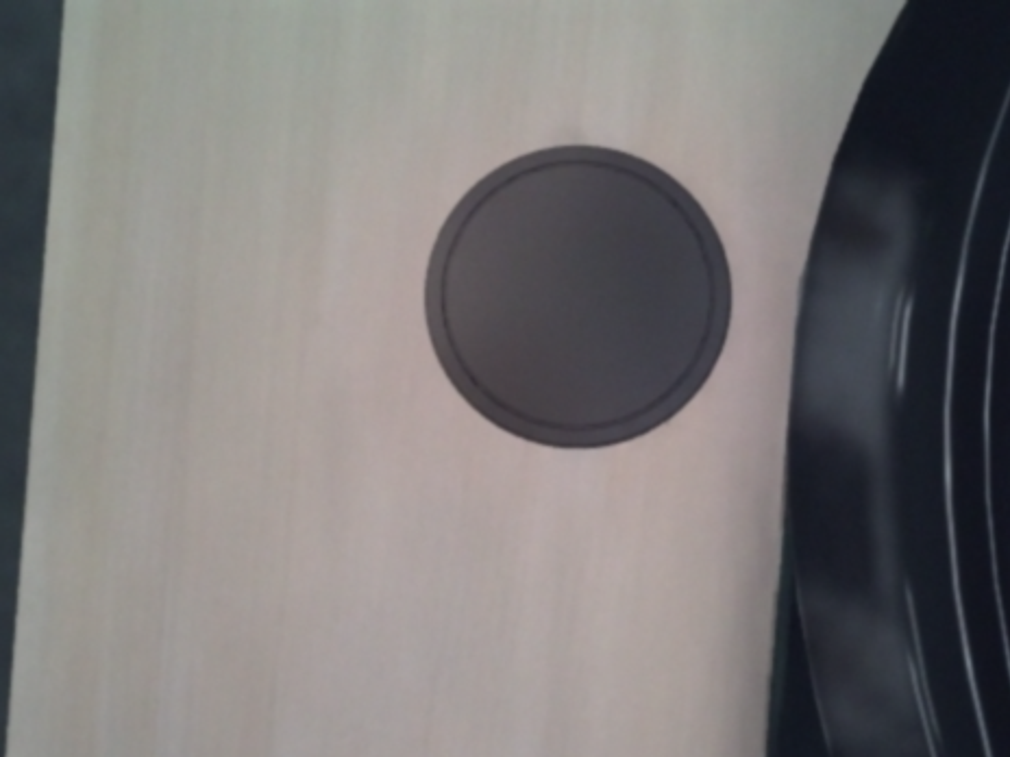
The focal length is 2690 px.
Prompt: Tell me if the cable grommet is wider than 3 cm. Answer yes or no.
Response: Yes.

